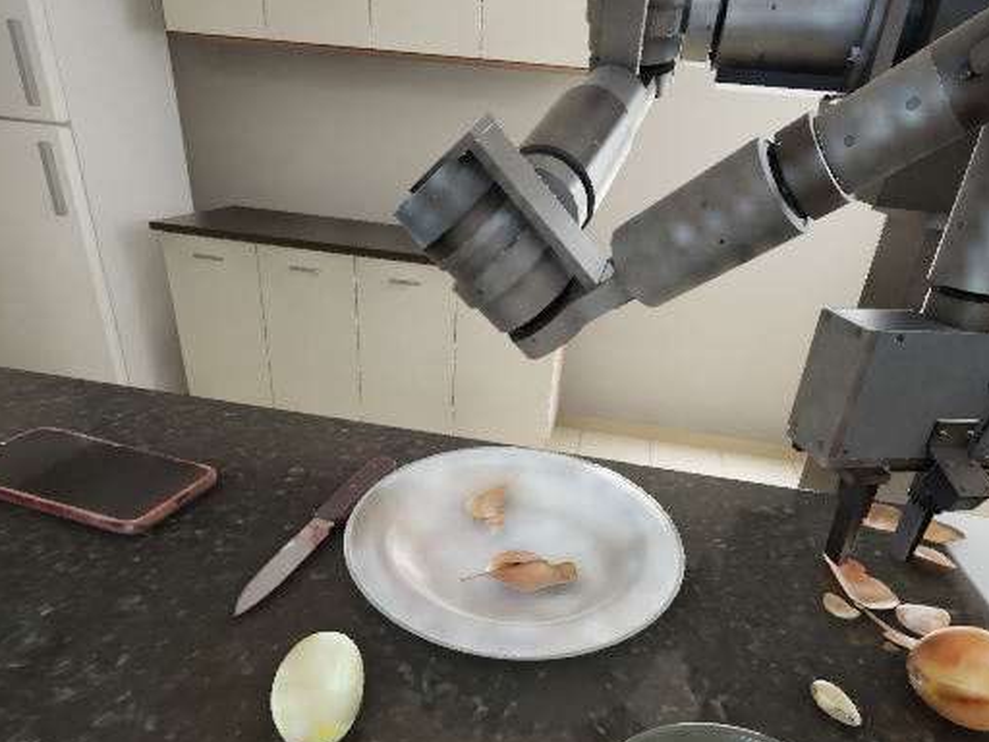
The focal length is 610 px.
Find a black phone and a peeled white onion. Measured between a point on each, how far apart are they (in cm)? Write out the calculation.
Black phone: at (134, 485), depth ≈ 45.2 cm
Peeled white onion: at (323, 700), depth ≈ 28.2 cm
Offset across the image ≈ 21.6 cm
Depth offset = 45.2 − 28.2 = 17.0 cm
Total distance = √(offset across the image² + depth offset²) = √(21.6² + 17.0²) = 27.5 cm
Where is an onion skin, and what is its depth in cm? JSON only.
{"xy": [875, 594], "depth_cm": 42.3}
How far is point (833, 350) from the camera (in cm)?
34.3
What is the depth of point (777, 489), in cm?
55.1
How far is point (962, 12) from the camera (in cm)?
51.8
